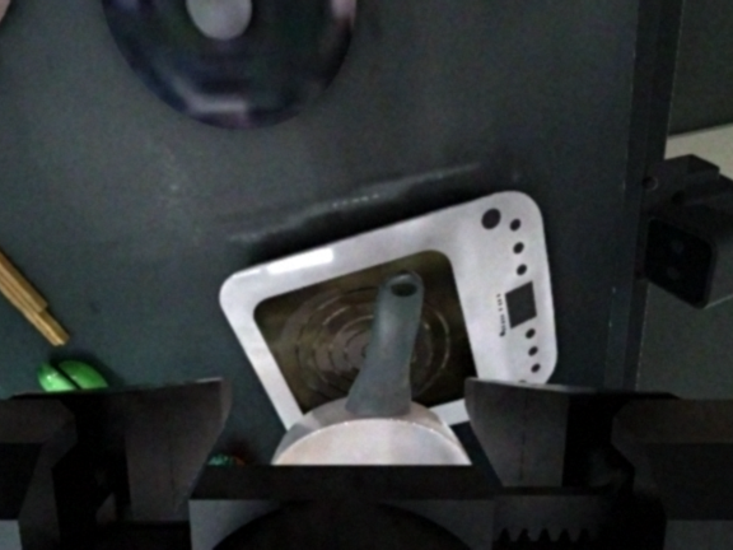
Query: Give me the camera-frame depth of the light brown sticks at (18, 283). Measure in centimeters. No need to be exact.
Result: Approximately 28 centimeters.
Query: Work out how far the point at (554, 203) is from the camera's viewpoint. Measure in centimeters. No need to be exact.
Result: Close to 29 centimeters.
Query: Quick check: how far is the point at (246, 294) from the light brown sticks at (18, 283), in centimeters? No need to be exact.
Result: Close to 14 centimeters.
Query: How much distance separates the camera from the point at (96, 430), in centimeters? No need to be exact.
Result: Looks like 11 centimeters.
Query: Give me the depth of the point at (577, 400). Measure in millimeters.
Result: It's 115 millimeters away.
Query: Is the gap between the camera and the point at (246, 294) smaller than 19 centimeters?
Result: No
